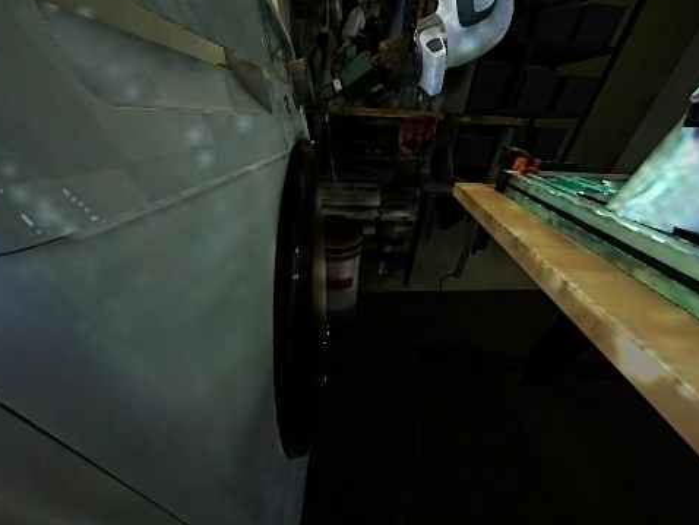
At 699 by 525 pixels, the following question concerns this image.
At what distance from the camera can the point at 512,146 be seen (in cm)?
45.6

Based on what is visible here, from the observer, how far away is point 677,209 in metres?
0.20

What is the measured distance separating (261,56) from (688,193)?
1.293 ft

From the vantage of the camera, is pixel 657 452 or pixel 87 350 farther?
pixel 657 452

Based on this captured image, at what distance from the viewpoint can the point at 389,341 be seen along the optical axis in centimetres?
108.6

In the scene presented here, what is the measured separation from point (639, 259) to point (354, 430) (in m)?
0.85

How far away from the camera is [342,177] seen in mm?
1053

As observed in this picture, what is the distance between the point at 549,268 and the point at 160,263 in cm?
31.5

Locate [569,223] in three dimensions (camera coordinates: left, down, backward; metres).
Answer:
(-0.285, -0.052, -0.280)

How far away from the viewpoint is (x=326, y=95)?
1.381 ft

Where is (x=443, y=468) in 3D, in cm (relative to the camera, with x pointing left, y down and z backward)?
(-29.4, 63.1, -70.0)

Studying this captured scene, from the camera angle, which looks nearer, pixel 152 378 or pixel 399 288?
pixel 152 378

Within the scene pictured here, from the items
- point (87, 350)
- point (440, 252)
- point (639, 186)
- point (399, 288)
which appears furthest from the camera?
point (440, 252)

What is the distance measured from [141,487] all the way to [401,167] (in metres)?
1.14

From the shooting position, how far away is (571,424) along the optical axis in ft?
2.65

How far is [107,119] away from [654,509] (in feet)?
4.36

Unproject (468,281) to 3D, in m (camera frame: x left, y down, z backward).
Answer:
(-0.825, 0.125, -1.522)

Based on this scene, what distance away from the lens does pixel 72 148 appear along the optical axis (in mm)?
63

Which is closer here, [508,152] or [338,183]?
[508,152]

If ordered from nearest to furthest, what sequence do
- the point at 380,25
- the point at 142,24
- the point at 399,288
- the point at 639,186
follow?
1. the point at 142,24
2. the point at 639,186
3. the point at 380,25
4. the point at 399,288

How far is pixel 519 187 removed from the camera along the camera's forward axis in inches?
15.00

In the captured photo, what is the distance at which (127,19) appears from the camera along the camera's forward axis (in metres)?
0.10

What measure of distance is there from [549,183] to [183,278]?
487mm
